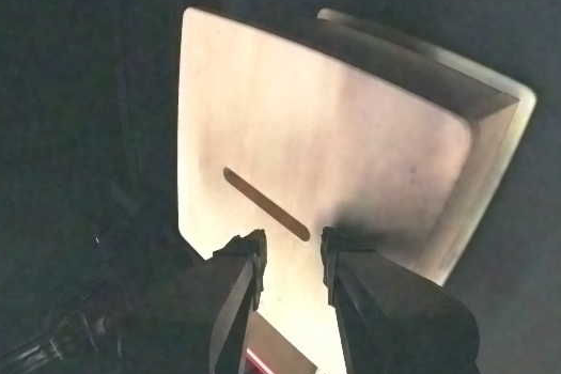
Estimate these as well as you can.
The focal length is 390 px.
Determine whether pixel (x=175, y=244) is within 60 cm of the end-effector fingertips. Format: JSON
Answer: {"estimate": true}
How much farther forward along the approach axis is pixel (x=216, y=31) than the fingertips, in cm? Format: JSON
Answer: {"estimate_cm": 5.7}
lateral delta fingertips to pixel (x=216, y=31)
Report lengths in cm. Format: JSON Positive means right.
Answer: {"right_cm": -3.3}
